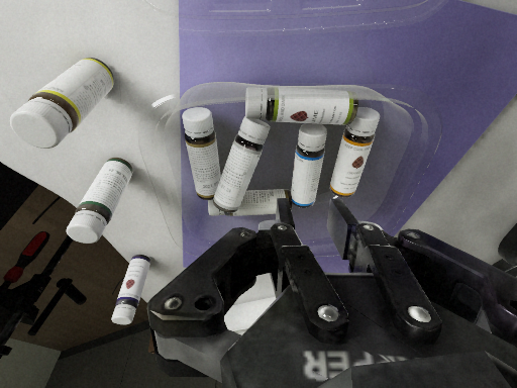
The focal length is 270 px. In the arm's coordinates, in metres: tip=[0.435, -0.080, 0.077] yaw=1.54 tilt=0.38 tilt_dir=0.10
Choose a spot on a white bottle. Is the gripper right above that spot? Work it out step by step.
White bottle: pixel (311, 177)
Spot straight below the gripper: (291, 146)
Offset right in the image ≈ 0.015 m
Offset up in the image ≈ -0.015 m
Image right, in the arm's axes = (cos(yaw), sin(yaw)) = (cos(1.54), sin(1.54)) = (0.031, 1.000)
Image up, in the arm's axes = (-sin(yaw), cos(yaw)) = (-1.000, 0.031)
Move = offset right * image right + offset up * image up = 0.015 * (0.031, 1.000) + (-0.015) * (-1.000, 0.031) = (0.015, 0.015) m
Target = tip + move = (0.435, -0.080) + (0.015, 0.015) = (0.450, -0.065) m
Distance to move = sqrt(0.015^2 + 0.015^2) = 0.021 m
Lined up (within 0.02 m)? 0.021 >= 0.02, so no
